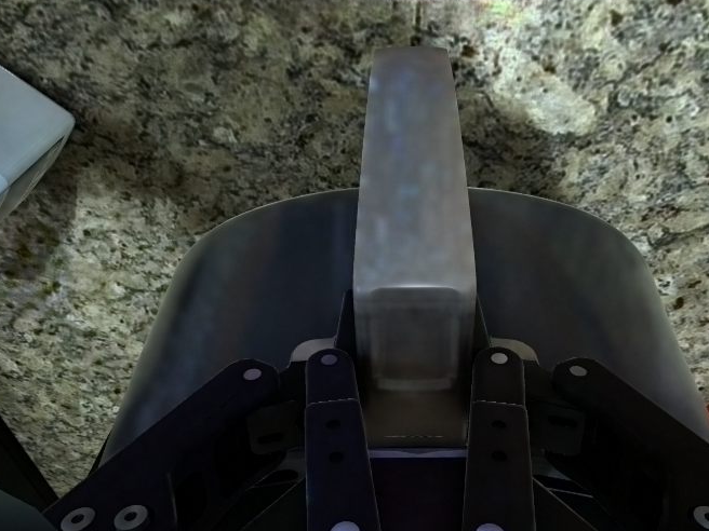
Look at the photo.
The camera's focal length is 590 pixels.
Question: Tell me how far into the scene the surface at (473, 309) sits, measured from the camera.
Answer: around 5.5 in

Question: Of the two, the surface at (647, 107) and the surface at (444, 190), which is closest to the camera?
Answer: the surface at (444, 190)

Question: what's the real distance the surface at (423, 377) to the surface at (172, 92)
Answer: around 11.0 in

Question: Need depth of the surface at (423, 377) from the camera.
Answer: around 6.1 in

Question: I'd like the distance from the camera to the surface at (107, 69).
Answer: around 14.2 in

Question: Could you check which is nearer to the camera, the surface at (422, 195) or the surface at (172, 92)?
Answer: the surface at (422, 195)

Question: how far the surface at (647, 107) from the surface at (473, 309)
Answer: around 10.3 in

